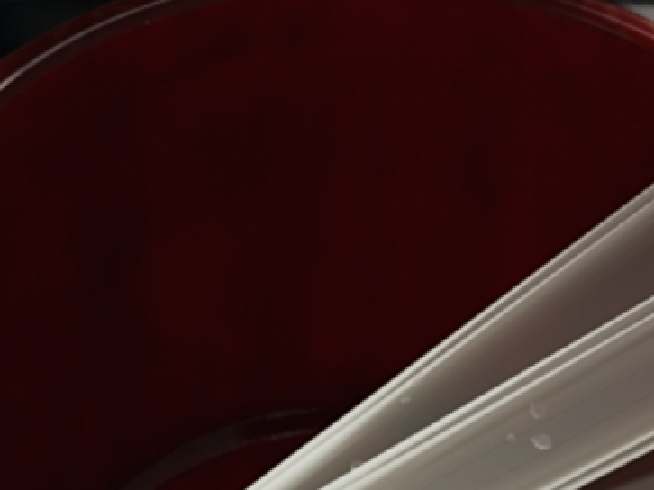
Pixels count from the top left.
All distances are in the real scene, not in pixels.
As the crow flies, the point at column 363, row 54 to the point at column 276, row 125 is 12 mm.
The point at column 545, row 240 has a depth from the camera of 157 mm.
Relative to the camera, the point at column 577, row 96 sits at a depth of 143 mm.
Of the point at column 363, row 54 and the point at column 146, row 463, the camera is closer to the point at column 363, row 54.
